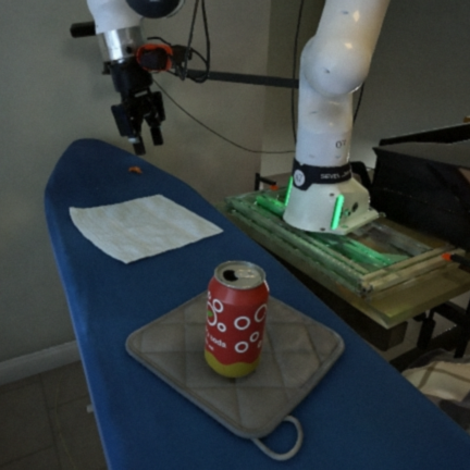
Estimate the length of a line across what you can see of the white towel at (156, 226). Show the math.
Physical size ≈ 24.1 cm
Opposite edges: (84, 237), (206, 219)
Apparent size = sqrt((206 - 84)^2 + (237 - 219)^2) = 123 px
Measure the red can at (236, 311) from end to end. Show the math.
Physical size ≈ 12.5 cm
Opposite edges: (233, 377), (240, 261)
Apparent size = sqrt((240 - 233)^2 + (377 - 261)^2) = 116 px
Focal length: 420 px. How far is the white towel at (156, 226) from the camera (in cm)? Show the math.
Distance = focal length * physical size / apparent size = 420 * 24.1 / 123 = 82.3 cm
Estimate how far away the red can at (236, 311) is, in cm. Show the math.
Distance = focal length * physical size / apparent size = 420 * 12.5 / 116 = 45.3 cm
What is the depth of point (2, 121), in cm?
128.9
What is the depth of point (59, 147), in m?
1.397
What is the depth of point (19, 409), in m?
1.534
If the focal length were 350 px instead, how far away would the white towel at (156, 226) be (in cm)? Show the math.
Distance = focal length * physical size / apparent size = 350 * 24.1 / 123 = 68.6 cm
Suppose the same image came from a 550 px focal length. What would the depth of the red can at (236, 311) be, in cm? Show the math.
Distance = focal length * physical size / apparent size = 550 * 12.5 / 116 = 59.3 cm
